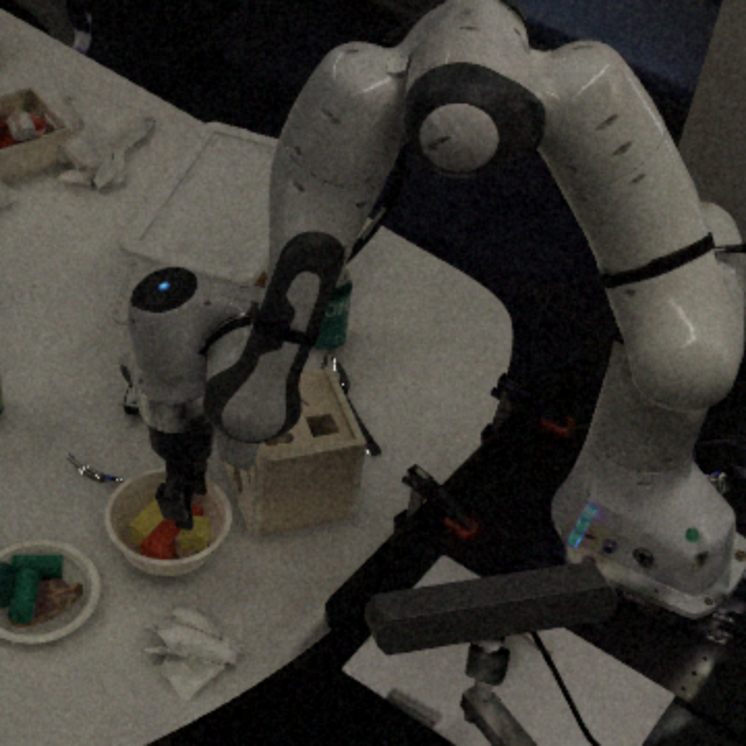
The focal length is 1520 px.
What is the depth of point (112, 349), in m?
2.138
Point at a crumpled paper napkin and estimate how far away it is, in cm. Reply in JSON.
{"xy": [185, 662], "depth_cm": 176.1}
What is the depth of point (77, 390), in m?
2.076
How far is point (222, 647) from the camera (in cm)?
176.3
